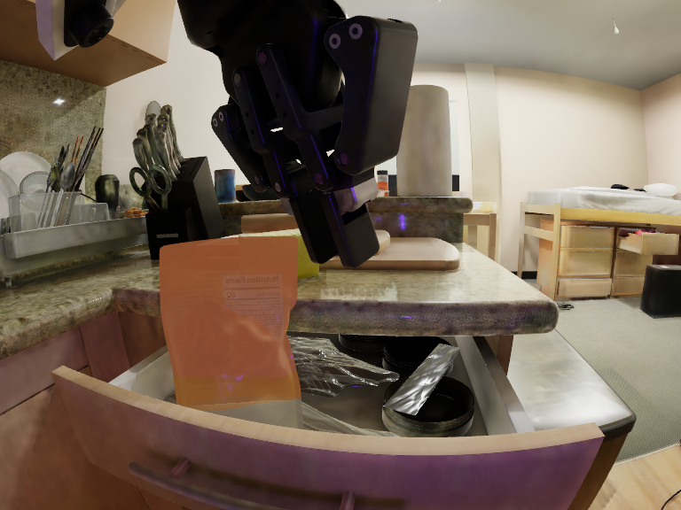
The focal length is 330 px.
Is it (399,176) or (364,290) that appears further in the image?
(399,176)

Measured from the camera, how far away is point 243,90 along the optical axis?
5.34 inches

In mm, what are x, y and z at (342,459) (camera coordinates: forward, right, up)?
(174, 1, -124)

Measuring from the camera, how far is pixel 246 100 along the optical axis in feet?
0.450

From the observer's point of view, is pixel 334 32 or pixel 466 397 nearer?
pixel 334 32

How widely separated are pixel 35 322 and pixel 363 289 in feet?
1.305

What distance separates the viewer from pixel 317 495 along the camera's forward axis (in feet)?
0.604

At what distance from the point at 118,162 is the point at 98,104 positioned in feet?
0.795

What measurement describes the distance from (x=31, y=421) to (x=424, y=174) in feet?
2.841

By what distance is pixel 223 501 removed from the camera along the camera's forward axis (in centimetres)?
16.3

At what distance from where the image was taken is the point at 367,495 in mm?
177

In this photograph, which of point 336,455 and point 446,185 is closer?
point 336,455

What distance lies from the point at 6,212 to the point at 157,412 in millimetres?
719

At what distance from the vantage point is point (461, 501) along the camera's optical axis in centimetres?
16.7

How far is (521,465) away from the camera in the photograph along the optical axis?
6.13 inches

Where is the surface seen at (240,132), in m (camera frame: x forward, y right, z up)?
(0.178, -0.058, 0.072)

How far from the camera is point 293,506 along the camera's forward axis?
19.1 centimetres
